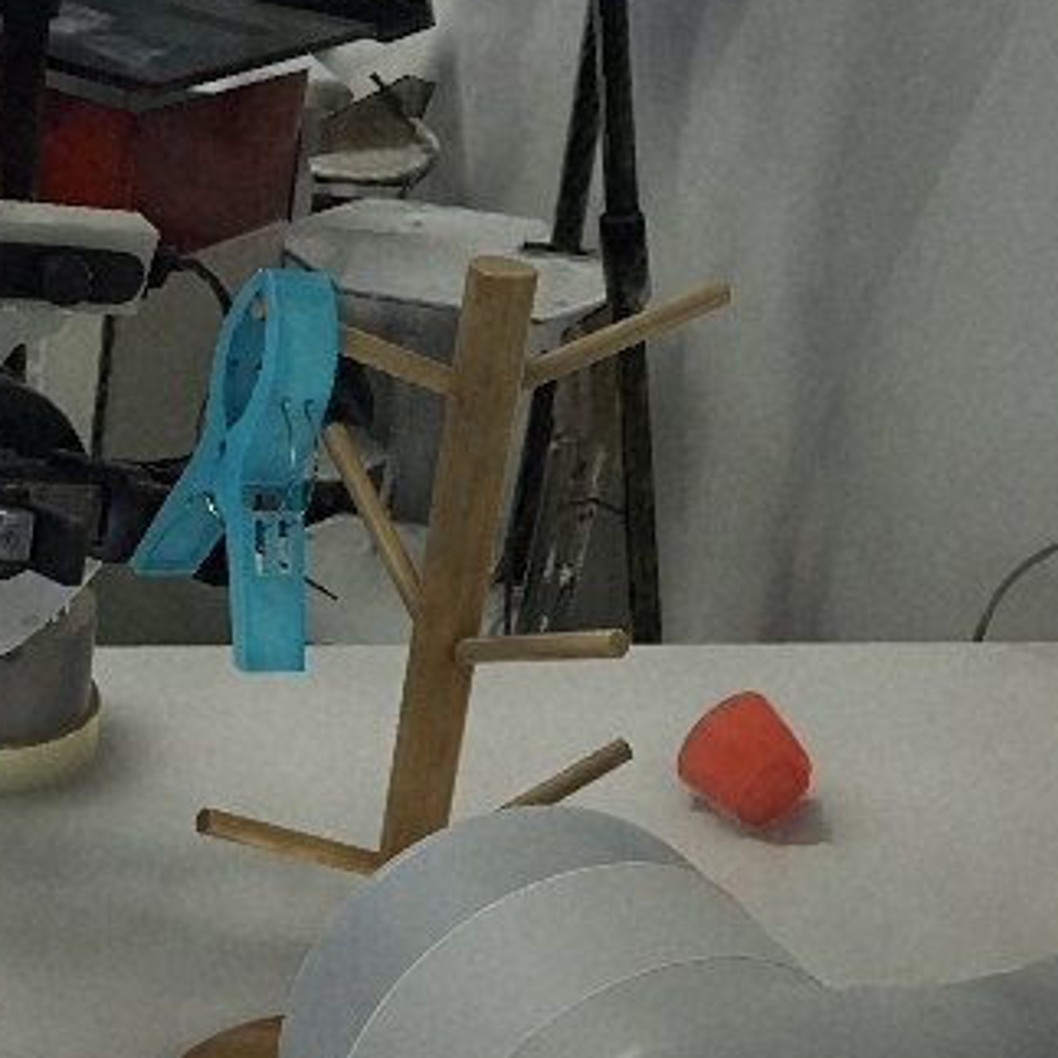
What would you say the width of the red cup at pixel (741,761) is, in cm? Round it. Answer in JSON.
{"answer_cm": 6}

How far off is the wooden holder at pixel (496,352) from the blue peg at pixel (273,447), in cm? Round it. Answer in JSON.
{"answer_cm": 8}

